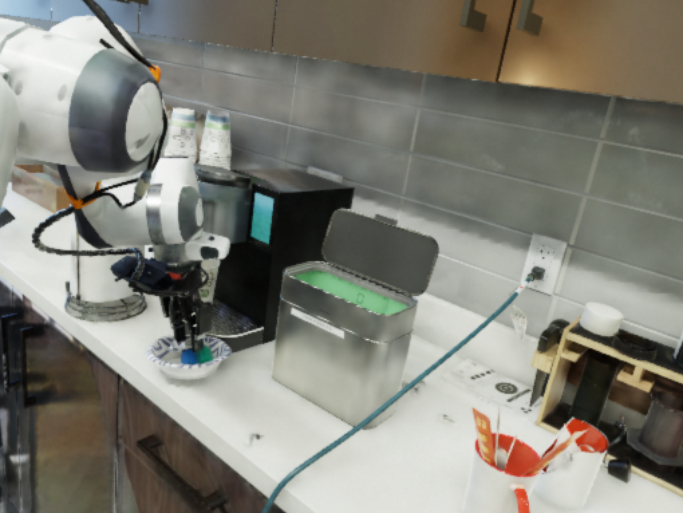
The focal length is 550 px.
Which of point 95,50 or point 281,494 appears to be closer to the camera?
point 95,50

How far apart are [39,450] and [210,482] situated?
0.751 m

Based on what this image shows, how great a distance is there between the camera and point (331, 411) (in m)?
0.952

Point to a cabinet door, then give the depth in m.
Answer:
(59, 454), 1.322 m

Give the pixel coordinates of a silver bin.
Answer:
(327, 324)

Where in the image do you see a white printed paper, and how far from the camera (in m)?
[466, 379], 1.132 m

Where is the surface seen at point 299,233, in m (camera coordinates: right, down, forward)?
(-0.087, -0.047, 1.134)

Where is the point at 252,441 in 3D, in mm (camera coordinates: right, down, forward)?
(-138, 287, 850)

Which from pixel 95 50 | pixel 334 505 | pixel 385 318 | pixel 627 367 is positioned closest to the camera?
pixel 95 50

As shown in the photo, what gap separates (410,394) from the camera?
1.054m

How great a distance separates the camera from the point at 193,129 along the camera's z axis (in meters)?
1.528

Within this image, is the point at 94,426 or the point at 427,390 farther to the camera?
the point at 94,426

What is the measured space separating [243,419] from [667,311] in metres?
0.770

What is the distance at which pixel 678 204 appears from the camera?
939mm

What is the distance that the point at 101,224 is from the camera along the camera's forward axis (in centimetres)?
80.5

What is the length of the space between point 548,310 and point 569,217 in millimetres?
194

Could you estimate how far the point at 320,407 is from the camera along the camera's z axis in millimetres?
968

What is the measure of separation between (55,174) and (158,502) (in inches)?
53.40

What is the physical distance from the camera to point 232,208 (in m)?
1.086

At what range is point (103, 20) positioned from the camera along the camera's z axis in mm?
477
